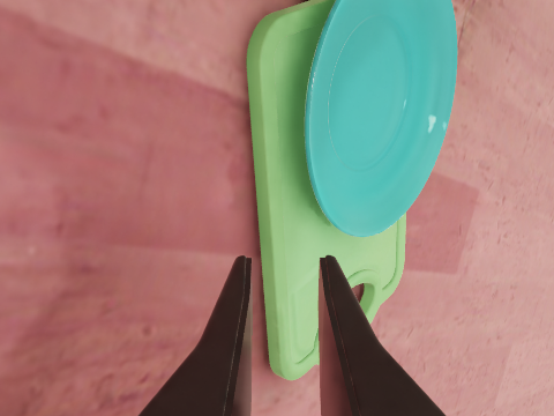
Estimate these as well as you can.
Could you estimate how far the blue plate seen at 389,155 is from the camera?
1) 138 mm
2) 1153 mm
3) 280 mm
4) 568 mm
3)
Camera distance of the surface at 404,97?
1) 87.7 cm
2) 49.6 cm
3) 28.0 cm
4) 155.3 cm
3)
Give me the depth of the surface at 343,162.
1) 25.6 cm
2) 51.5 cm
1)
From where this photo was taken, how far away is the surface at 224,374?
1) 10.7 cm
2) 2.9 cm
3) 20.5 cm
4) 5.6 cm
1)
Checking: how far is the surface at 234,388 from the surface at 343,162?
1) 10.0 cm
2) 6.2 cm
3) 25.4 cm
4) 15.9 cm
4)
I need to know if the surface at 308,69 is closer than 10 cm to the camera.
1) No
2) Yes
1)
